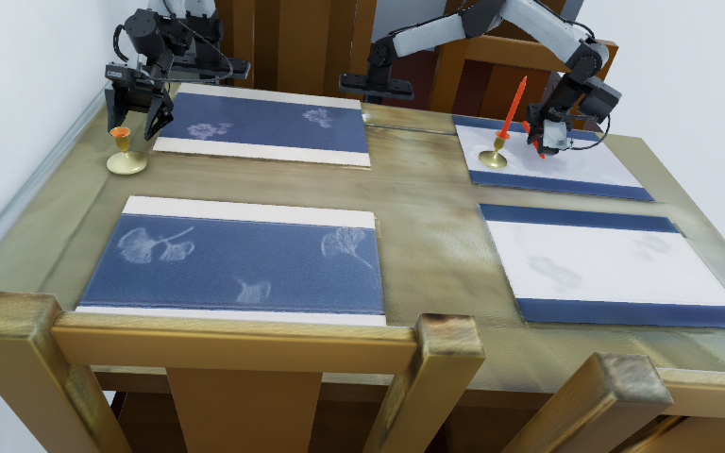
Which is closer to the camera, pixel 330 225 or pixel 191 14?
pixel 330 225

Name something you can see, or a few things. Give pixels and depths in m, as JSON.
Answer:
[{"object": "brass candle holder", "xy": [131, 159], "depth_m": 0.899}, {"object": "blue placemat", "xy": [238, 131], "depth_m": 1.047}, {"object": "white placemat", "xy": [637, 256], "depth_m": 0.931}, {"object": "red candle", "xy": [511, 114], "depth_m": 1.027}]

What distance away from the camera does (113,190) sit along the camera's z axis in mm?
856

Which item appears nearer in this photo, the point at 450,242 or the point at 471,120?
the point at 450,242

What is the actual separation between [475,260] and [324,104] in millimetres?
590

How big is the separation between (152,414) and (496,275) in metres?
0.680

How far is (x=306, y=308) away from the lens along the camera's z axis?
0.718 meters

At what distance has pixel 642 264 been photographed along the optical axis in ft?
2.997

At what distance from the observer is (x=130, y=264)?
73.0 centimetres

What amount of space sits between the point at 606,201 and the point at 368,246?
602 mm

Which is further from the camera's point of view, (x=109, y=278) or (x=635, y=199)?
(x=635, y=199)

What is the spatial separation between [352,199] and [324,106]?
0.365 meters

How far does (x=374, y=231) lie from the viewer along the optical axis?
0.869 meters

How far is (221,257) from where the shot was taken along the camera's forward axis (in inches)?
30.26

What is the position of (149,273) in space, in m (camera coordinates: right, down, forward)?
(-0.330, 0.072, 0.723)

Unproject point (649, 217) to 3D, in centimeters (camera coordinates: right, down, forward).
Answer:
(63.6, -2.0, 103.6)

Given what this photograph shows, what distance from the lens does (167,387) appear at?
63.5cm

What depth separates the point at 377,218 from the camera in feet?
2.975
